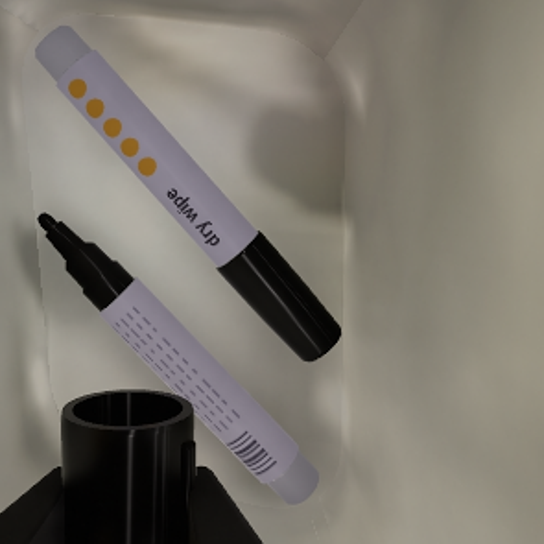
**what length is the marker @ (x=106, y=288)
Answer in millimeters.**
122 millimetres

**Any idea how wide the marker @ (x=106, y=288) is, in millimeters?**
16 millimetres

